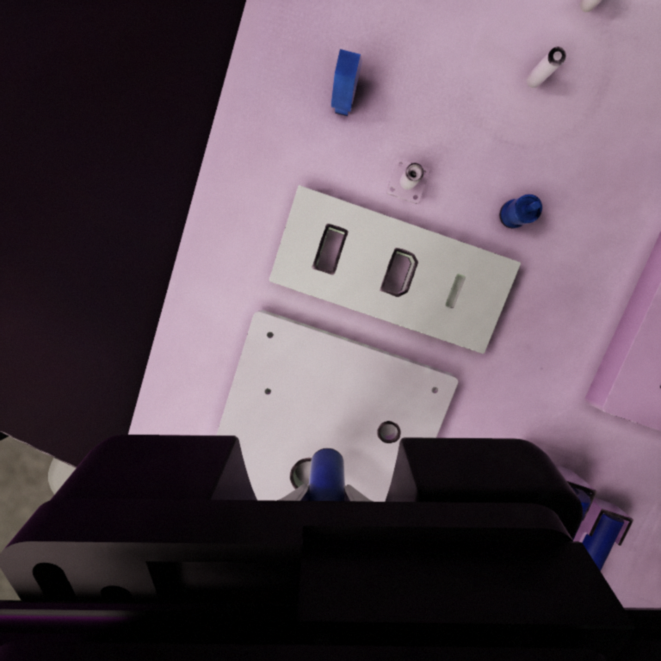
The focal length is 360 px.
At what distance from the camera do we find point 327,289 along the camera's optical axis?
0.599ft

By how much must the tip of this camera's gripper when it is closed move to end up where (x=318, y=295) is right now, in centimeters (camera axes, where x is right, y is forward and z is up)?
(-0.4, 3.0, 8.6)

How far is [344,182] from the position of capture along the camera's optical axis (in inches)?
7.22

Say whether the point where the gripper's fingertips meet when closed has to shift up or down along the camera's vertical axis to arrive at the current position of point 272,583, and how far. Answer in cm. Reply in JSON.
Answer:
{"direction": "up", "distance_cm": 4.0}

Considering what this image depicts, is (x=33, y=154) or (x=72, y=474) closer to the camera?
(x=72, y=474)

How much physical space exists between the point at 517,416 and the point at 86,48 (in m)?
0.29

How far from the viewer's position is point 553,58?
157mm

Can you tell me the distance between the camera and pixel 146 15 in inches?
7.07

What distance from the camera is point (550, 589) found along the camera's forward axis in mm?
33

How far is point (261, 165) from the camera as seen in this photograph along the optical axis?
18.3 centimetres

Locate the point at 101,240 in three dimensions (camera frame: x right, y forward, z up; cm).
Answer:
(-12.4, 19.5, 4.8)

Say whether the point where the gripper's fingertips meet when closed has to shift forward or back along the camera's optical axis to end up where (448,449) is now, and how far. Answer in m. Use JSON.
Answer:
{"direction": "back", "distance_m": 0.105}

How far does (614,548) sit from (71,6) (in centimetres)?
41.0

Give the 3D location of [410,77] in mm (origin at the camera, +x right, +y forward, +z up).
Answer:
(39, 176, 123)

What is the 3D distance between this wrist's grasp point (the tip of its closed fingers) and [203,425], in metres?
0.09

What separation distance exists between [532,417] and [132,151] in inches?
10.10

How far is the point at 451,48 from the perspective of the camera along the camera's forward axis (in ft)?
0.57

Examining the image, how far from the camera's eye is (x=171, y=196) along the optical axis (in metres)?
0.19

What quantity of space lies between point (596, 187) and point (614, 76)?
5.1 centimetres

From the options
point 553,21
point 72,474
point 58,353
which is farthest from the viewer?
point 58,353

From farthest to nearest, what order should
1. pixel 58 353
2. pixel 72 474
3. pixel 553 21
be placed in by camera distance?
pixel 58 353, pixel 553 21, pixel 72 474

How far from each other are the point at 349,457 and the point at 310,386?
4.5 centimetres

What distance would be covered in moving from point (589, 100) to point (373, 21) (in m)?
0.11

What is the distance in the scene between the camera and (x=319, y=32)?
0.17m

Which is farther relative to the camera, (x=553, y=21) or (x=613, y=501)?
(x=613, y=501)

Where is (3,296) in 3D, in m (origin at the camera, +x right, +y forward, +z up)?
(-0.181, 0.200, 0.019)

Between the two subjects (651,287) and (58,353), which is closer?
(651,287)
